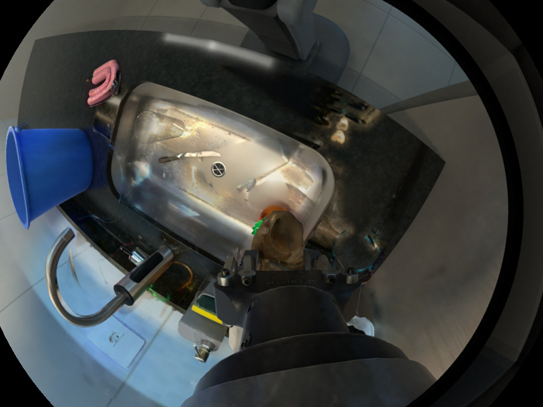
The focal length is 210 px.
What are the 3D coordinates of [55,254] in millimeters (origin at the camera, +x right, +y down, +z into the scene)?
(-302, 71, 165)

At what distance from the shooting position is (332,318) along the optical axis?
0.066m

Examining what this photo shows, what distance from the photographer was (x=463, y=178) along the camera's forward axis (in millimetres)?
253

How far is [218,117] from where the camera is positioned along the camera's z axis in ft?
1.642

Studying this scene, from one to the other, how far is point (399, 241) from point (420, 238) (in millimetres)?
66

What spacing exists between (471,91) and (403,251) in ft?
1.336

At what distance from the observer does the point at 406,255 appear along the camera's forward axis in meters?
0.338

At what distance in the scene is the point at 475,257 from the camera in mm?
177

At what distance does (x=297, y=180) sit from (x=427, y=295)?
401 mm

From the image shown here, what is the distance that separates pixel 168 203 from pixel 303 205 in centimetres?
39.9

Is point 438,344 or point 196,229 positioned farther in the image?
point 196,229

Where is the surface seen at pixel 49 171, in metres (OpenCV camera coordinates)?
(-0.546, -0.079, 0.287)

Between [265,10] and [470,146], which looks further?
[265,10]

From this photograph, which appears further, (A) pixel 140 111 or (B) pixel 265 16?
(A) pixel 140 111

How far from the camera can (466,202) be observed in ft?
0.754

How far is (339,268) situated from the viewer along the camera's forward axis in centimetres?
13.5

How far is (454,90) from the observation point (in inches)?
12.47
